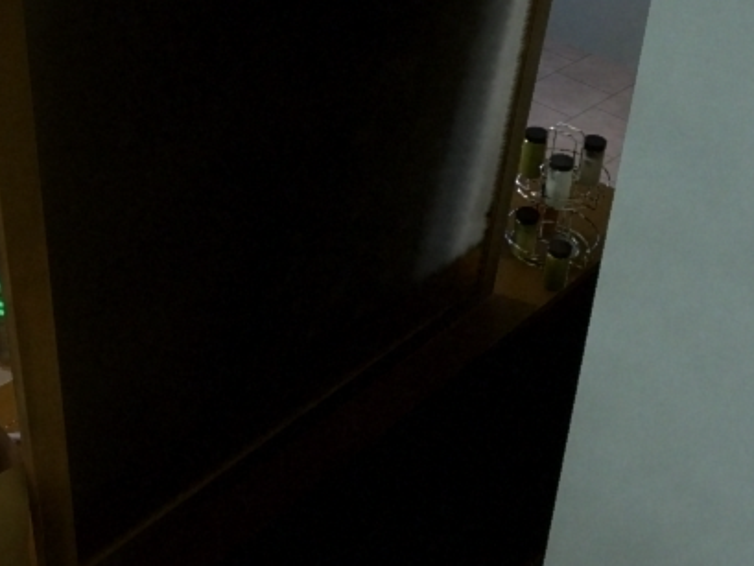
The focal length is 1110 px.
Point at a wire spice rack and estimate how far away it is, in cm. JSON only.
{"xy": [542, 242], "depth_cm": 209.6}
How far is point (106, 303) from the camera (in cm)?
117.4
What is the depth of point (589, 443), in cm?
195.5
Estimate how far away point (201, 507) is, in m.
1.51
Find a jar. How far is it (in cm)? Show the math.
Pixel: (561, 260)
Opposite edges: (552, 291), (561, 239)
Apparent size = sqrt((561 - 552)**2 + (291 - 239)**2) = 53 px
Real size ~ 9.4 cm
Depth = focal length * real size / apparent size = 1110 * 9.4 / 53 = 196.9 cm
